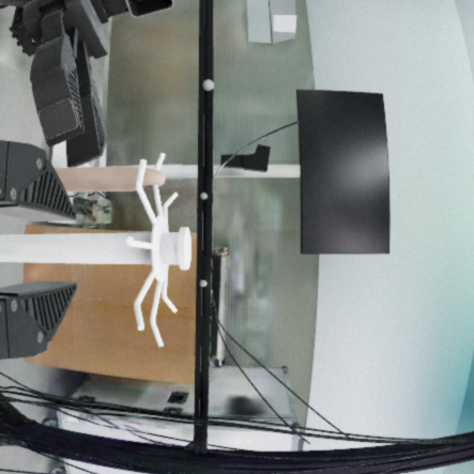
The vertical component of the surface at [96, 121]'s offset from the gripper axis, in the wrist image, is 101 millimetres up.
Moving straight along its axis, the tool tip reaches the level of the white utensil stand at [54, 250] after 13 millimetres.
To center the white utensil stand at [54, 250] on the tool axis, the gripper moves 7 millimetres left and 0 millimetres up.
